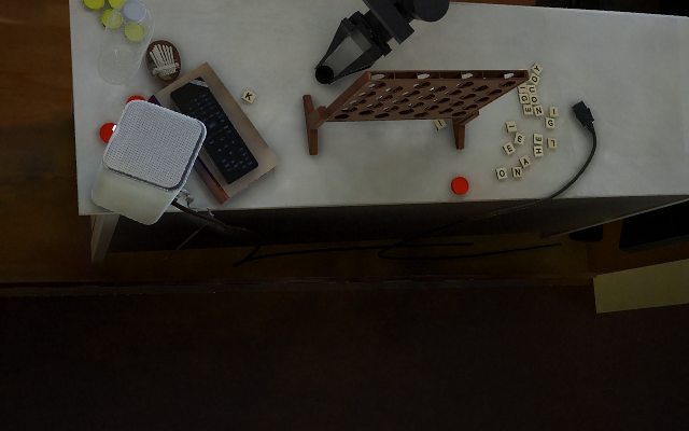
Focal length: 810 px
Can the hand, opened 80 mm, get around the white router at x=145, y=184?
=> Nope.
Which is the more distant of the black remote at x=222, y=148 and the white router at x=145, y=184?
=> The black remote.
